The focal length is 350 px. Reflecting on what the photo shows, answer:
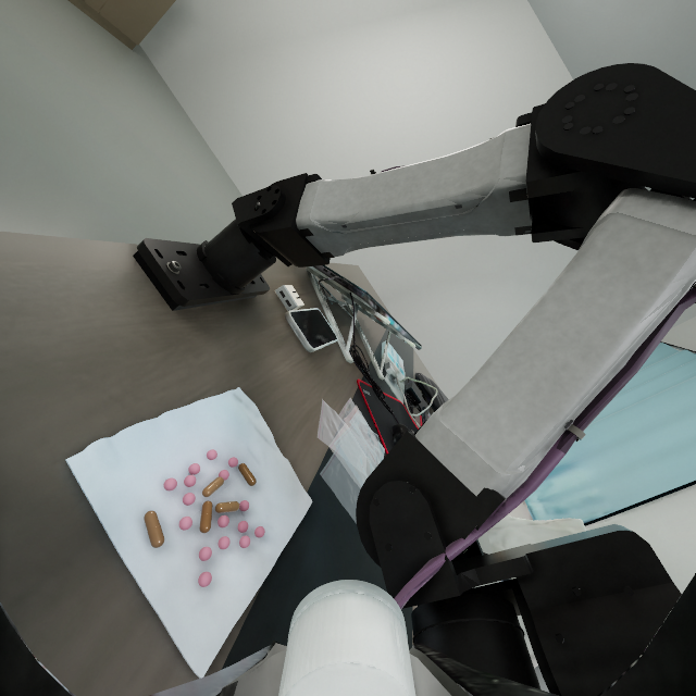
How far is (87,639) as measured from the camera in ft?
0.518

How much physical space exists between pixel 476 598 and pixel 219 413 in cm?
23.2

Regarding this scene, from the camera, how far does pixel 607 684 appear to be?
0.436ft

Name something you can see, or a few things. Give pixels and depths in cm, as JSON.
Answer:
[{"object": "empty zip bag", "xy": [358, 459], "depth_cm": 48.3}, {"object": "white napkin", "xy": [145, 452], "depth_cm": 22.8}]

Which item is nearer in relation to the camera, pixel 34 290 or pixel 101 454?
pixel 101 454

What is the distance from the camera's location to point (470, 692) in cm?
5.0

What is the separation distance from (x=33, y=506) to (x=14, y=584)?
3.3cm

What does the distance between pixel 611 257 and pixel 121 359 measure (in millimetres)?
320

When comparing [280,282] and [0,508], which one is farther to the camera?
[280,282]

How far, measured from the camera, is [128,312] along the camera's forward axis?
286 mm

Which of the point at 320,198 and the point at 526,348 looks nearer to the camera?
the point at 526,348

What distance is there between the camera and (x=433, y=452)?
0.619ft

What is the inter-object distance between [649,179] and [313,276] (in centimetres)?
69.7

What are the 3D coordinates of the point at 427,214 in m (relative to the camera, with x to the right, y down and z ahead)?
(0.063, -0.105, 0.272)

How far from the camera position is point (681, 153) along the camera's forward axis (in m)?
0.167

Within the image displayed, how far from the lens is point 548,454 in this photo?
18.3cm

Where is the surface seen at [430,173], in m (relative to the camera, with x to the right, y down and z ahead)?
(0.064, -0.137, 0.272)

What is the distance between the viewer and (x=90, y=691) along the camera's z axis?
15.0 cm
